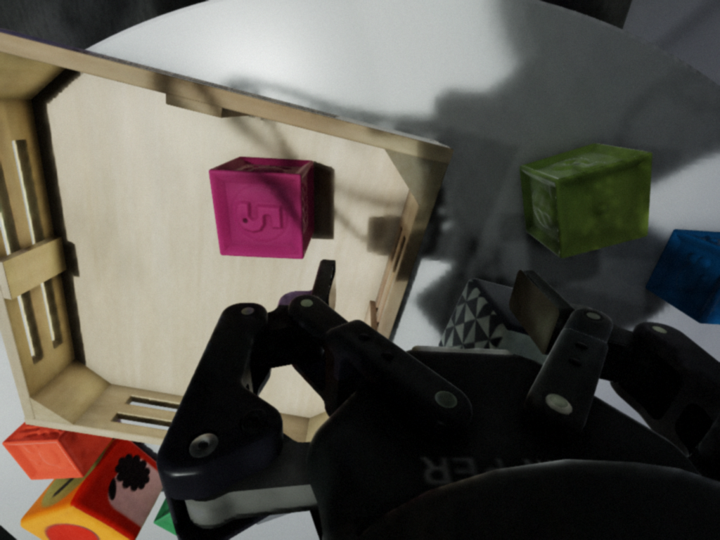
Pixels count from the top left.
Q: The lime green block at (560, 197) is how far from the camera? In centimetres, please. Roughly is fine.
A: 20 centimetres from the camera.
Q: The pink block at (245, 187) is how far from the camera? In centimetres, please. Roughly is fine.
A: 20 centimetres from the camera.
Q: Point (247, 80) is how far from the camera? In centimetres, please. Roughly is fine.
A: 22 centimetres from the camera.
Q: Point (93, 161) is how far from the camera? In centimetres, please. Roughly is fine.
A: 24 centimetres from the camera.
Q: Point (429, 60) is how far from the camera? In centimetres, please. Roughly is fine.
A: 22 centimetres from the camera.
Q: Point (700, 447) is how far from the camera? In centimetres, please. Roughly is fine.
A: 8 centimetres from the camera.
